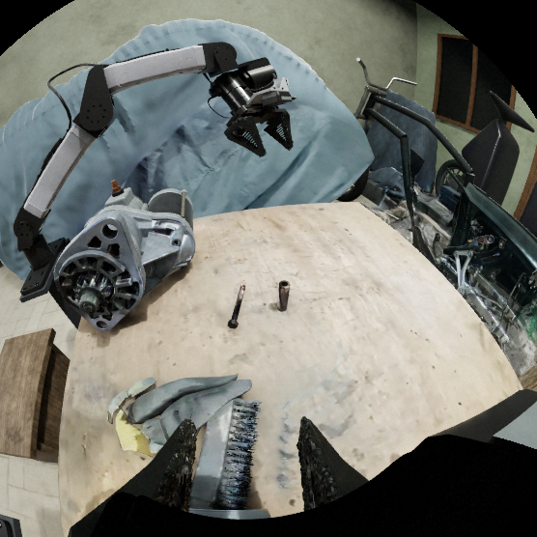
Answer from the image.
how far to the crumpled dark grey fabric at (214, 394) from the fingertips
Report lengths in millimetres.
101 mm.

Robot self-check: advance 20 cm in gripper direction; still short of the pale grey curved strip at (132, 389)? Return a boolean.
False

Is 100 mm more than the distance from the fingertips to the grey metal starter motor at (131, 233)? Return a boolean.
False

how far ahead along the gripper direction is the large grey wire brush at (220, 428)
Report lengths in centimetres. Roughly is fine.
That'd be 5 cm.

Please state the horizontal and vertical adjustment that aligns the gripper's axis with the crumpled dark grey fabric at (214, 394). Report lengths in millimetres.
Move the gripper 27 mm left and 62 mm down.

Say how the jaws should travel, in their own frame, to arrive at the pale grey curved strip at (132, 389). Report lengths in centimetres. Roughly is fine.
In the end effector's own frame, reaching the pale grey curved strip at (132, 389) takes a move of 12 cm left, 9 cm down and 9 cm forward.

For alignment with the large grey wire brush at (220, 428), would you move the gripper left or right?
Confirmed: left.

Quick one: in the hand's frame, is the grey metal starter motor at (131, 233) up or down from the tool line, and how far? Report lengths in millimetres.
Move the gripper 59 mm up.

